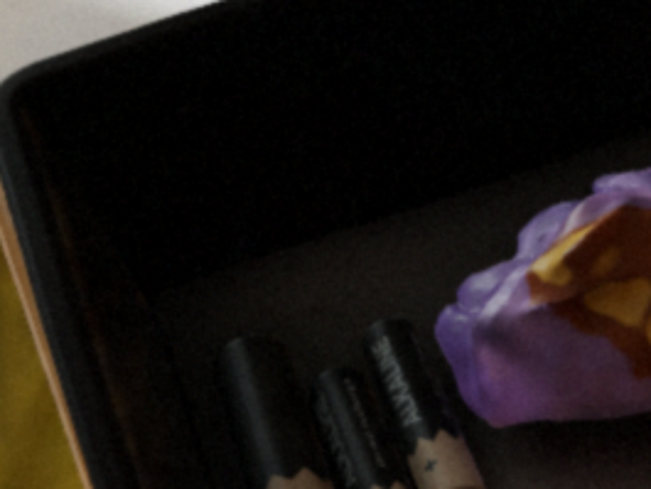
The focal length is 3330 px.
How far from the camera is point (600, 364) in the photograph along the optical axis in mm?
541

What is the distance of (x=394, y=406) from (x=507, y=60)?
0.076 metres

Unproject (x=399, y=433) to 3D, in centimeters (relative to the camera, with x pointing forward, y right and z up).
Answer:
(56.0, 1.2, -3.2)

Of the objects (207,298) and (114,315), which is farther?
(207,298)

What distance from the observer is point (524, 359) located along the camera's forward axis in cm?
54.3

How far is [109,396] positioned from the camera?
525 millimetres

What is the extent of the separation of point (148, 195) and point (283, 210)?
0.083 feet

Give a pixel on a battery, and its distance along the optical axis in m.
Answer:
[382, 345], 0.571 m

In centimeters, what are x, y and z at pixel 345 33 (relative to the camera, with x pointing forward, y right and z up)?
(59.4, 0.4, 3.8)

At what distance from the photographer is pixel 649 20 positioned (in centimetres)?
60.4

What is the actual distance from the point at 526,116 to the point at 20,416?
387mm

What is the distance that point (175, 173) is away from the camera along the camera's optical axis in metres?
0.598

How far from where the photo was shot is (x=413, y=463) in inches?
21.79

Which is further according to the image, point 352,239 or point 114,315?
point 352,239

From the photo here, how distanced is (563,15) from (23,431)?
1.302 feet

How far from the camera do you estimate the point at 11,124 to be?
1.892 feet

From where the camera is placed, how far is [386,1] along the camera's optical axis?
59.2 centimetres
